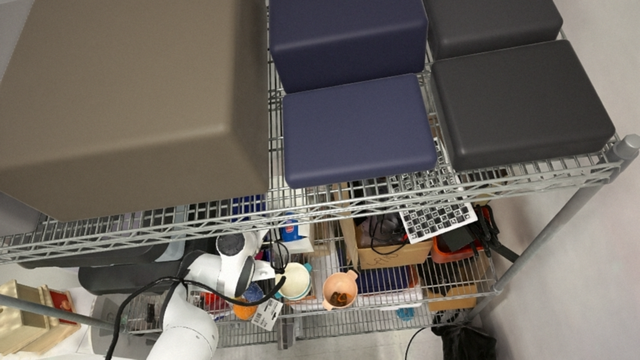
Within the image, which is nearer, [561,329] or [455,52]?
[455,52]

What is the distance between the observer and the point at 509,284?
57.34 inches

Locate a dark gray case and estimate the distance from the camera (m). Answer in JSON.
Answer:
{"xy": [498, 130], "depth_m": 0.579}

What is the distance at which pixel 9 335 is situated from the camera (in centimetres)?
122.4

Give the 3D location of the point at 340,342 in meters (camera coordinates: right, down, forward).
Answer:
(0.106, 0.821, 2.020)

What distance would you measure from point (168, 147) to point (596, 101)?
0.600 meters

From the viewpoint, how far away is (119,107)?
1.784 ft

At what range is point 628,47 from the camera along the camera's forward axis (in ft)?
2.157

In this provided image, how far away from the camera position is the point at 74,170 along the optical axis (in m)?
0.552

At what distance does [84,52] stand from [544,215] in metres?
1.105

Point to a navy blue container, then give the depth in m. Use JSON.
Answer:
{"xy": [383, 134], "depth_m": 0.632}

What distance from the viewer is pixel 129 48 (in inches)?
23.58

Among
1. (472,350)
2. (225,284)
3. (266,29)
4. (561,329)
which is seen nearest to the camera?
(266,29)

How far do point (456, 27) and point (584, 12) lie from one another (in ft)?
0.943

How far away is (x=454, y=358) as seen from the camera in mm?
1723

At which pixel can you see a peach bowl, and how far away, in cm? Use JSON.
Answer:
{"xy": [335, 282], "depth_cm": 141.8}

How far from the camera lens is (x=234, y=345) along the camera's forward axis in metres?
1.960

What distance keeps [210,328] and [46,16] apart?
2.086 feet

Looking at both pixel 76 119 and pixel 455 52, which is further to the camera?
pixel 455 52

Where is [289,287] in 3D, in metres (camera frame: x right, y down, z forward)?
(-0.109, 0.386, 1.444)
